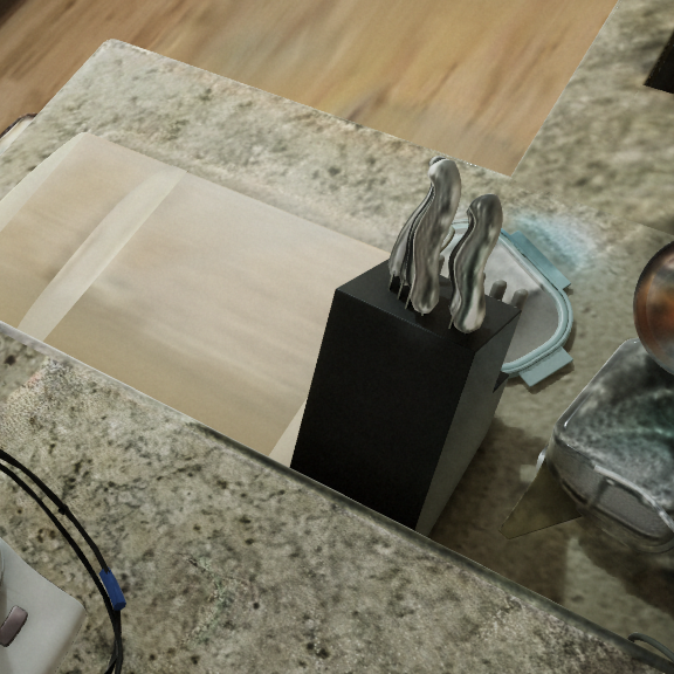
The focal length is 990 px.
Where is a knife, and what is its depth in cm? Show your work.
Position in the image: (467, 313)
Opposite edges: (461, 330), (487, 193)
Apparent span = sqrt((487 - 461)^2 + (330 - 193)^2) = 139 px
Real span: about 11.1 cm
Depth = focal length * real span / apparent span = 990 * 11.1 / 139 = 79.1 cm
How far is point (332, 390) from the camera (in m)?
0.842
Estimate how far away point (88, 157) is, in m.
1.187
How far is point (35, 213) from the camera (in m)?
1.149
